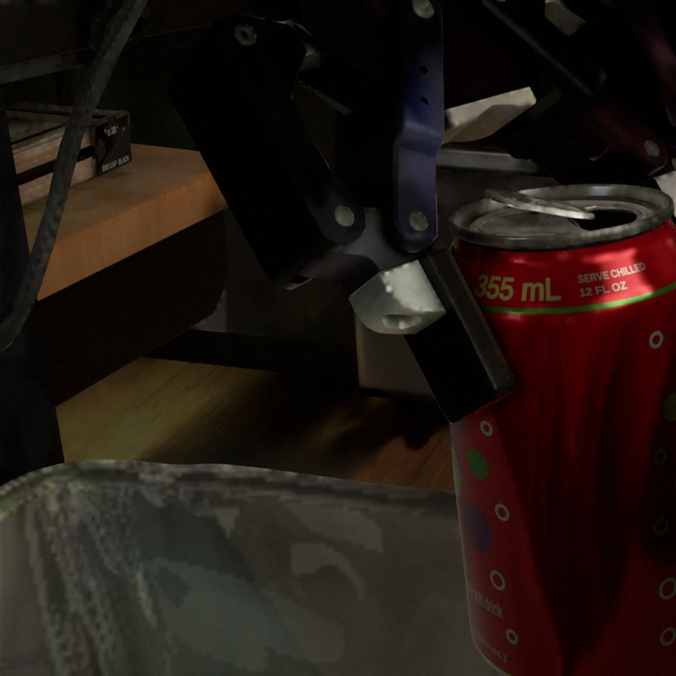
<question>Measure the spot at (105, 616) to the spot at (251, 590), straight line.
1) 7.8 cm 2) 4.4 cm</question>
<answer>1</answer>
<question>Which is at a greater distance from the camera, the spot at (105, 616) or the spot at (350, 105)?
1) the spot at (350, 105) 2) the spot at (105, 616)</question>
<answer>2</answer>
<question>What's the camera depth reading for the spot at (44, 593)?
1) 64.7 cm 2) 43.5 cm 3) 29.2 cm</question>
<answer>1</answer>
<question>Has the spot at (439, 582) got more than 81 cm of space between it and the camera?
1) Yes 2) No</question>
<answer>2</answer>
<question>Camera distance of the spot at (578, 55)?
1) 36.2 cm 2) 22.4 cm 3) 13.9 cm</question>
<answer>1</answer>
